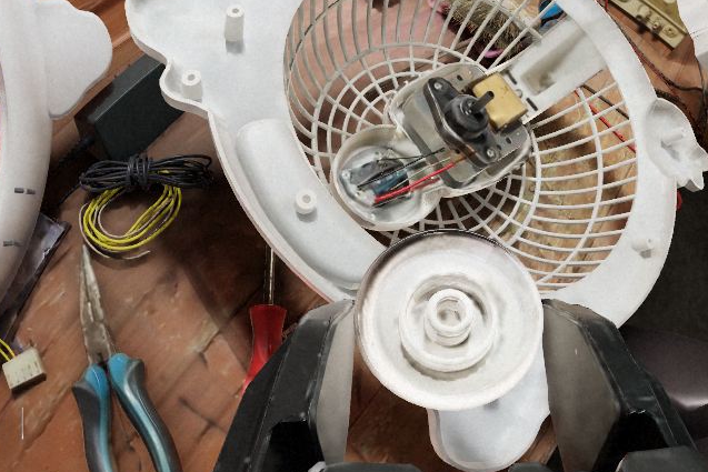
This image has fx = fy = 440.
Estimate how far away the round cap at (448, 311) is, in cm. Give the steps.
Physical span ≈ 4.6 cm
Edge pixels: (448, 227), (448, 410)
Span in the image = 410 − 227 = 183 px
Depth = focal length × physical span / span in the image = 440 × 4.6 / 183 = 11.1 cm
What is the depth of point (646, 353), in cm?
36.3
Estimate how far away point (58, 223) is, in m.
0.212
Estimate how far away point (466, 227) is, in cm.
28.6
